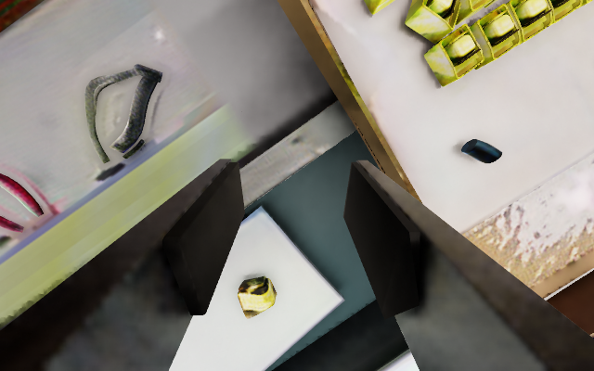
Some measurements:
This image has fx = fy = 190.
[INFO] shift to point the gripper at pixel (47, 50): Left: 30 cm, up: 8 cm.
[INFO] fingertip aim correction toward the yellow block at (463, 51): Right: 10 cm, up: 5 cm.
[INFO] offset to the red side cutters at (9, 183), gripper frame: Left: 36 cm, down: 7 cm, forward: 16 cm.
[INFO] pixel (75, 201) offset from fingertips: Left: 29 cm, down: 10 cm, forward: 15 cm.
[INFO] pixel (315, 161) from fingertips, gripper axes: Right: 2 cm, down: 3 cm, forward: 12 cm.
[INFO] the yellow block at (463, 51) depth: 11 cm.
